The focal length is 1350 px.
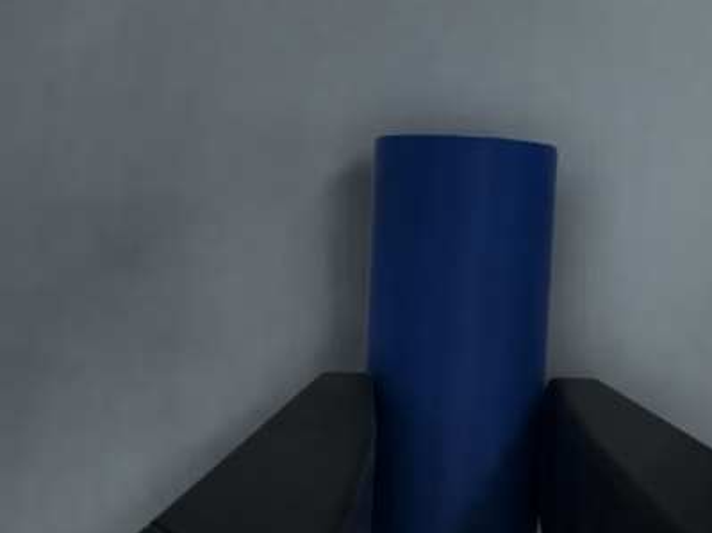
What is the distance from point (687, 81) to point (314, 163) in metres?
0.034

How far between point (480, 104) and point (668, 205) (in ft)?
0.062

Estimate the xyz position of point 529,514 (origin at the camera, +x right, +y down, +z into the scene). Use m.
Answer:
(0.014, 0.020, 0.106)

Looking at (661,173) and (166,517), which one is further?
(661,173)

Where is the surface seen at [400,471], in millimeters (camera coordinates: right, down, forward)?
(3, 16, 104)

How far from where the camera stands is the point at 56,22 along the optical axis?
0.117 metres

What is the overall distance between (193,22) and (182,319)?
0.084 feet

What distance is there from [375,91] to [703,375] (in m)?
0.038

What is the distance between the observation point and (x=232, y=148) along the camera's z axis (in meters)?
0.117

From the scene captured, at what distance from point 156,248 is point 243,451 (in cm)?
3.5

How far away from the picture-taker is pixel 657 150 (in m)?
0.118

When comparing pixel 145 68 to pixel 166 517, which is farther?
pixel 145 68

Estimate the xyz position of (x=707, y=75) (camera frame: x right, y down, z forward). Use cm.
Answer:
(3.1, -1.7, 11.8)

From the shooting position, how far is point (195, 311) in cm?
11.8

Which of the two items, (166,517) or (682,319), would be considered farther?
(682,319)

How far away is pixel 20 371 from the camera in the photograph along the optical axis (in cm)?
11.7

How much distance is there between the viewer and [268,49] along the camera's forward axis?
0.384 ft

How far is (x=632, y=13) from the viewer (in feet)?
0.385

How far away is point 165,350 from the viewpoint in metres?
0.118

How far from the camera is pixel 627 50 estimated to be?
117mm
